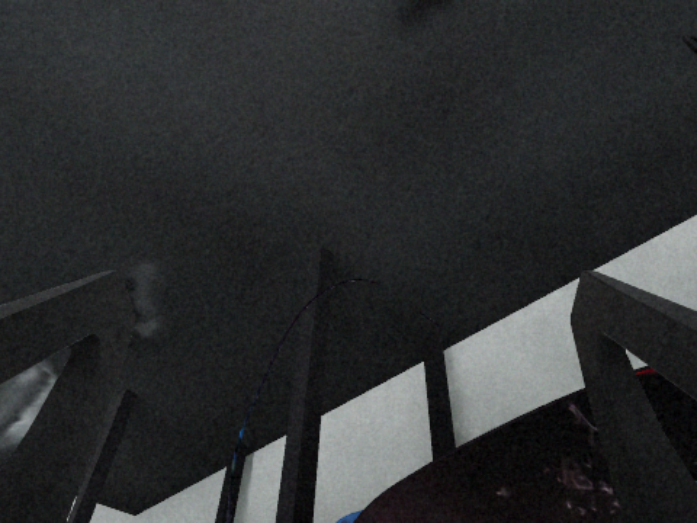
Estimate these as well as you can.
point <584, 224>-point <416, 417> closer to camera - Point <584, 224>.
more remote of point <690, 429> and point <267, 292> - Point <267, 292>.
point <29, 39> to point <267, 292> dist - 700 millimeters.
